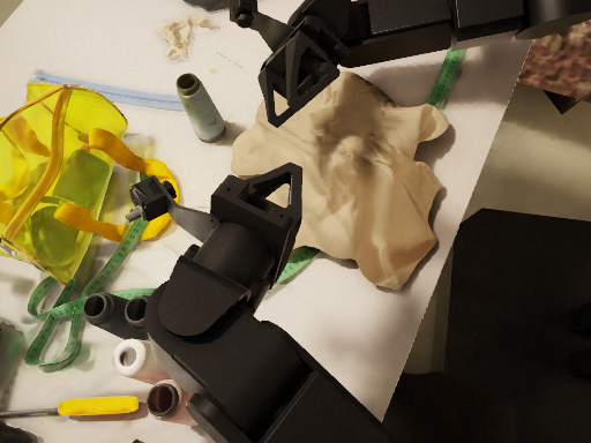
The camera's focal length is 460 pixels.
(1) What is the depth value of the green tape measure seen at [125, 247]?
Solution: 66.7 cm
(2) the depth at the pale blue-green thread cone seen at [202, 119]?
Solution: 67.6 cm
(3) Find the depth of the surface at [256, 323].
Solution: 31.6 cm
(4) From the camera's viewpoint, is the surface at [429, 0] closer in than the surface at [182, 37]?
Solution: yes
